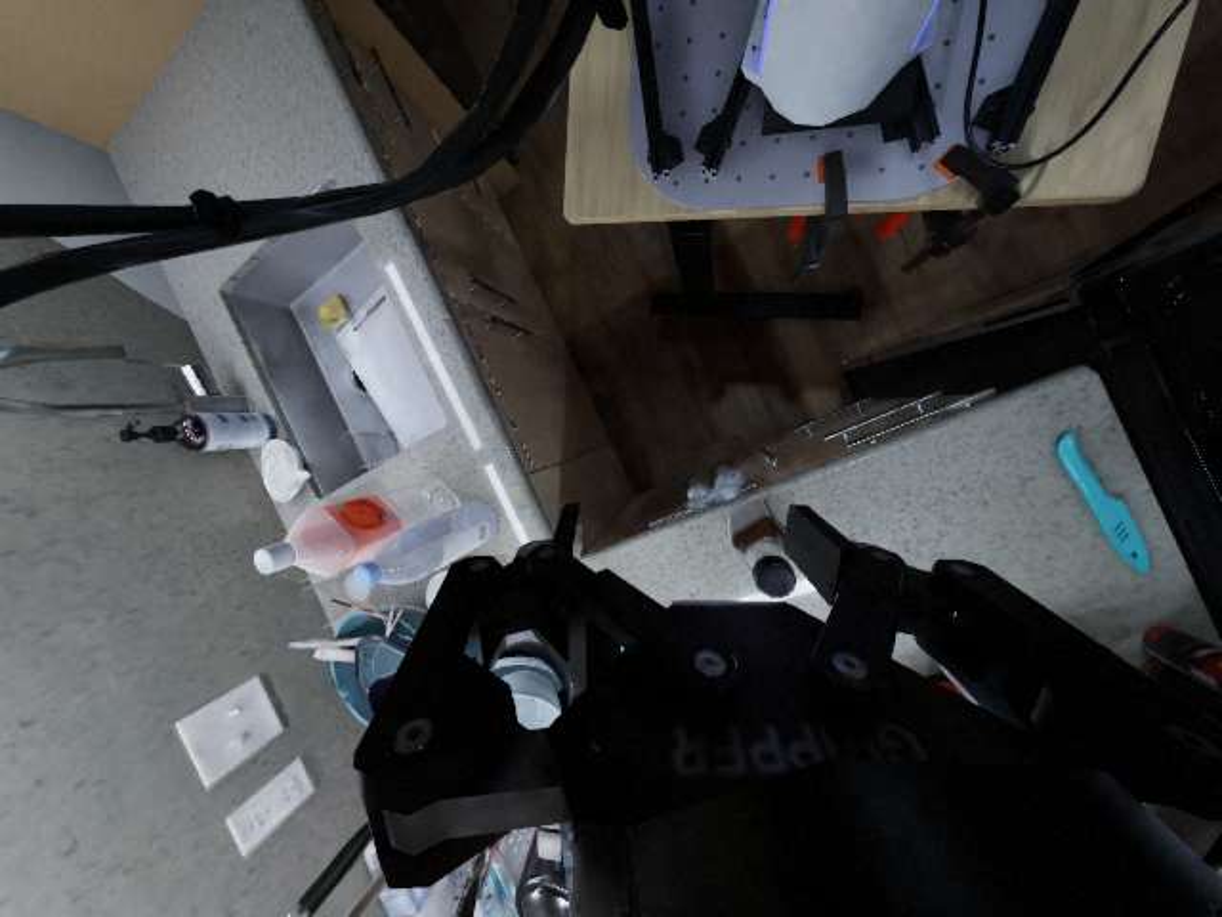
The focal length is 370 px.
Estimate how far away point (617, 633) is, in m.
0.08
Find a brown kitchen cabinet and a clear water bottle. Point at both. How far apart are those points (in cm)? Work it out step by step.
Brown kitchen cabinet: pixel (810, 434), depth: about 99.6 cm
Clear water bottle: pixel (442, 539), depth: about 56.7 cm
Offset in the image plane: about 81.8 cm
Depth offset = 99.6 - 56.7 = 42.9 cm
Total distance = sqrt(offset in the image plane^2 + depth offset^2) = sqrt(81.8^2 + 42.9^2) = 92.4 cm
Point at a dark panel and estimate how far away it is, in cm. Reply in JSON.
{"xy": [990, 314], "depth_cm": 57.0}
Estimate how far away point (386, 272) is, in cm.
70.4
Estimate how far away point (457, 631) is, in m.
0.08
